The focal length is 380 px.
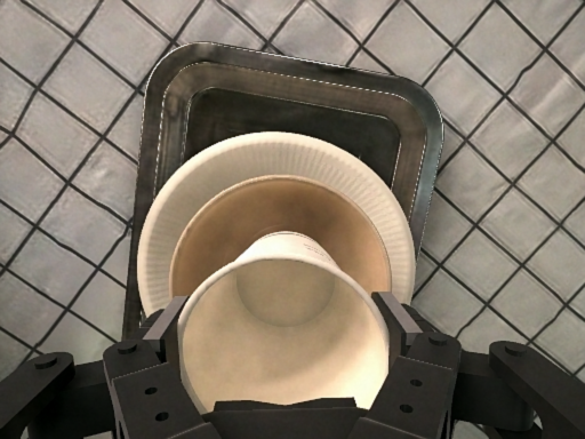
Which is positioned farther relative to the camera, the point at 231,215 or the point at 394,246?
the point at 394,246

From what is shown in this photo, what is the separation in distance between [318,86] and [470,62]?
105 millimetres

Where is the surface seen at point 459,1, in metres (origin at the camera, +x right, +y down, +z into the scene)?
(0.107, -0.139, 0.240)

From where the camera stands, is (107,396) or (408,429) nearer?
(408,429)

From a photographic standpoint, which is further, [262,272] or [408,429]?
[262,272]

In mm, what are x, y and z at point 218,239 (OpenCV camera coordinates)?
(-45, 12, 230)

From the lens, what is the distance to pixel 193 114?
0.243 m

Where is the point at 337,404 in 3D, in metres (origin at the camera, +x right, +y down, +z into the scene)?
(0.010, 0.040, 0.082)

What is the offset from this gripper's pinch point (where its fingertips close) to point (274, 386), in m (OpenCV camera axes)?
(-0.004, 0.033, 0.011)

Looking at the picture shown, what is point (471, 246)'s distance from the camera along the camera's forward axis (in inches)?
10.57

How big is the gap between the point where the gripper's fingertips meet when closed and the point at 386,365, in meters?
0.043

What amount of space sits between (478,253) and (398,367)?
21.6cm

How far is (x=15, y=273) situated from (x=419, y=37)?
31.2cm

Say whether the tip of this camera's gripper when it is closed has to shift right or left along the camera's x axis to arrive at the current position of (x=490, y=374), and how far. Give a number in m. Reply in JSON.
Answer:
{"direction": "right", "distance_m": 0.055}

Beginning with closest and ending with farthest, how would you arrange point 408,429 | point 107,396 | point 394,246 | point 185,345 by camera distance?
point 408,429 < point 107,396 < point 185,345 < point 394,246

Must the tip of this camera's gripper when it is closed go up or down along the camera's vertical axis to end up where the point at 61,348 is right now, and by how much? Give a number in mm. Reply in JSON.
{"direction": "down", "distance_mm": 53}

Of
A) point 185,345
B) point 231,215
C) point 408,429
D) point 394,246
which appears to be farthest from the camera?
point 394,246

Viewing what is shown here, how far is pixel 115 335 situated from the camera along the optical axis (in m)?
0.267

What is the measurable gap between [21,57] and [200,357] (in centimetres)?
22.3

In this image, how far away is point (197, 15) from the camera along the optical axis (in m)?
0.234

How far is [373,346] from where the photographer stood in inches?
5.51

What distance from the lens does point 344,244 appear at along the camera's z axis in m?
0.233

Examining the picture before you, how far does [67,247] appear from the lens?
10.02 inches

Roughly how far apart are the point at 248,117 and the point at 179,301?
14.5 centimetres

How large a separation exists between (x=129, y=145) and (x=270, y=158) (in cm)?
9.3

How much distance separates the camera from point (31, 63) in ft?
0.769

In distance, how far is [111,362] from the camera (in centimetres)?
9.6
